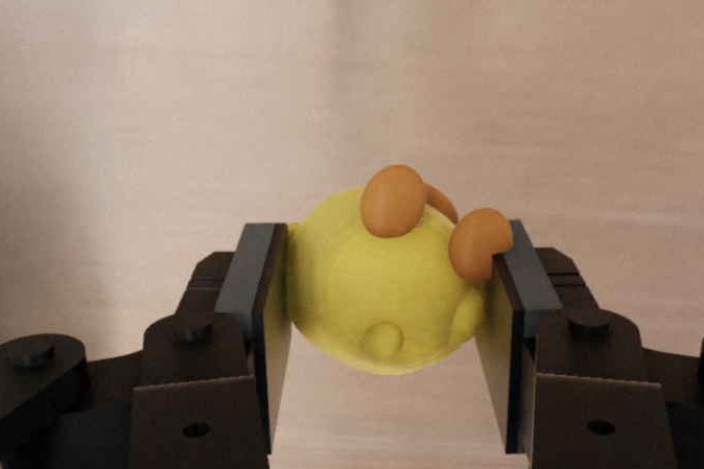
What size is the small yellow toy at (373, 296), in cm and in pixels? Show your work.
Actual size ≈ 3.2 cm
Endpoints: (341, 362), (429, 184)
Apparent size = sqrt((429 - 341)^2 + (362 - 184)^2) = 199 px
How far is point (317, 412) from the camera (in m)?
0.341
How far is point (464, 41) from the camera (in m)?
0.290
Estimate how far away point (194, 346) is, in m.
0.112
